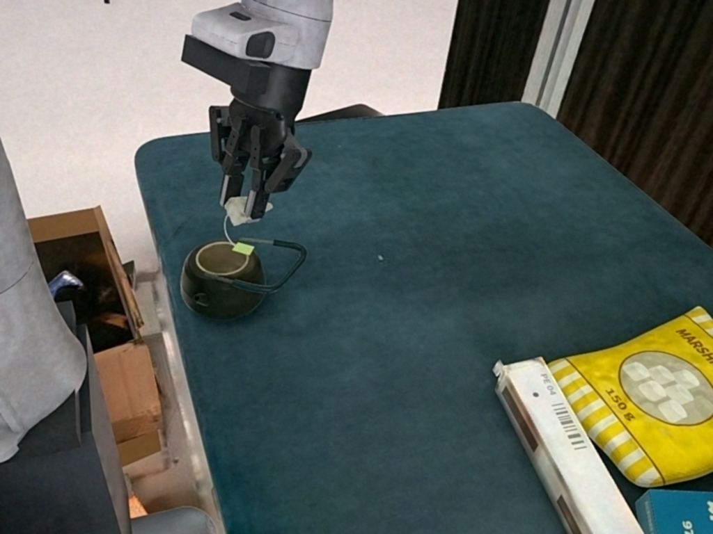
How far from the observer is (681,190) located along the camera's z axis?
1.153 meters

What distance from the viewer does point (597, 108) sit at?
1.221m

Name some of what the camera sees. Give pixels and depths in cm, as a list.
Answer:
- tea bag (238, 204): 70.0 cm
- dark round pot (225, 295): 68.2 cm
- long white carton (562, 480): 55.4 cm

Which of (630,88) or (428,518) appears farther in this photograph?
(630,88)

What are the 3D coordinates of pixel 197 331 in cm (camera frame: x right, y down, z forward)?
(-16.9, 6.8, 69.3)

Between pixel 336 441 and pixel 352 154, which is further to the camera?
pixel 352 154

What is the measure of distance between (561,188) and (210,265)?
539 millimetres

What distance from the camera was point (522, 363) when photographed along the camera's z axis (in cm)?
64.9

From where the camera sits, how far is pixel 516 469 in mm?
599

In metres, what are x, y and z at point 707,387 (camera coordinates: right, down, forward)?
(0.345, 0.119, 0.643)

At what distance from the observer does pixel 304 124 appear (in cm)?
105.6

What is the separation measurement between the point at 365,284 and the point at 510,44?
0.757m

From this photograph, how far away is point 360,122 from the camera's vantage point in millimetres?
1081

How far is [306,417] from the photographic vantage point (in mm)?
622

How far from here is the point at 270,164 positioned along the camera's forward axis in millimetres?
679

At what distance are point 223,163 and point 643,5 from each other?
80.2 centimetres

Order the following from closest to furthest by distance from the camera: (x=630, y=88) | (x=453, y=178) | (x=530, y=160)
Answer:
(x=453, y=178), (x=530, y=160), (x=630, y=88)

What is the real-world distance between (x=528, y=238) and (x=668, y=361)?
10.41 inches
